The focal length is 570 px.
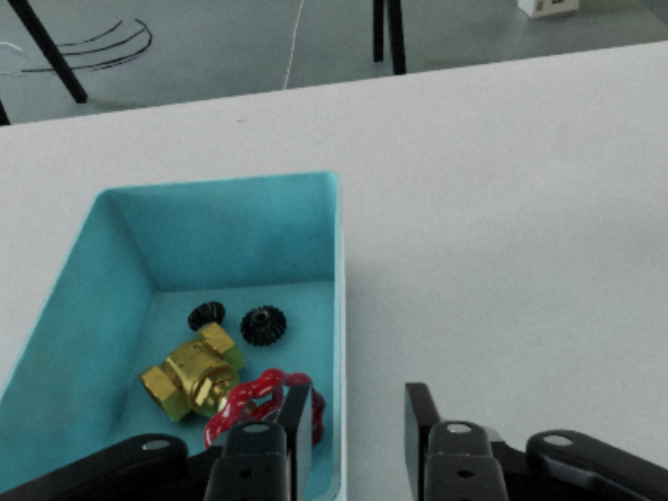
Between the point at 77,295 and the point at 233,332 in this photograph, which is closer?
the point at 77,295

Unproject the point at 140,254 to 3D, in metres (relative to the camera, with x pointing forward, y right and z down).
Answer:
(0.274, -0.092, 0.002)

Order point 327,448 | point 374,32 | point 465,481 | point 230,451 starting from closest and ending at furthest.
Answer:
point 465,481 < point 230,451 < point 327,448 < point 374,32

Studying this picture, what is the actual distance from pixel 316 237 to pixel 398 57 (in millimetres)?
1303

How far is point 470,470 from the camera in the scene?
3.38 inches

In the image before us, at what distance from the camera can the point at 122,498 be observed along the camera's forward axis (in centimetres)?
11.3

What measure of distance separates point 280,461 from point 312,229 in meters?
0.18

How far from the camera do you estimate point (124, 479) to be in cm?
10.0

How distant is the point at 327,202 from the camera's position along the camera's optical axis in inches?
9.96

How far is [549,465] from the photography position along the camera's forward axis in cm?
10.2

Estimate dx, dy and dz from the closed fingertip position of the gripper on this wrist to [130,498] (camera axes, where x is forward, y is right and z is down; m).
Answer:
(-0.054, -0.044, -0.002)

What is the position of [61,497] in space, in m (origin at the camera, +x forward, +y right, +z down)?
(0.091, -0.042, 0.038)

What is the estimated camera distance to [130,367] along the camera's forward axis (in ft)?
0.84

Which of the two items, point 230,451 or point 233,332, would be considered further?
point 233,332

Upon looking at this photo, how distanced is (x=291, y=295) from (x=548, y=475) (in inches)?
7.42

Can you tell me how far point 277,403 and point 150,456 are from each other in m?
0.09

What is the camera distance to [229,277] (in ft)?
0.93

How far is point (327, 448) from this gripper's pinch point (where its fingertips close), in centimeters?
6.9

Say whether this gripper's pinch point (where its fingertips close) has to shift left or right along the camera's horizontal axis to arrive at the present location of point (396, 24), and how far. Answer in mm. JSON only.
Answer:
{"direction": "right", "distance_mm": 150}

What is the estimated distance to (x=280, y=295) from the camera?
281 mm

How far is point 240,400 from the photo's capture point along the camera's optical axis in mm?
184

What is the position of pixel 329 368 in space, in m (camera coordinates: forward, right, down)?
(0.248, -0.002, 0.051)

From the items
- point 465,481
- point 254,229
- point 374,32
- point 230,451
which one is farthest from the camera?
point 374,32

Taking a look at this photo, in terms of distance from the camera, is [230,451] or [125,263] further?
[125,263]

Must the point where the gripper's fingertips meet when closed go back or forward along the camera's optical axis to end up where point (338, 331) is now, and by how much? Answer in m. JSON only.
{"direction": "forward", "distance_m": 0.022}

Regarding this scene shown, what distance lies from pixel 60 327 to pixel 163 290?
8.0cm
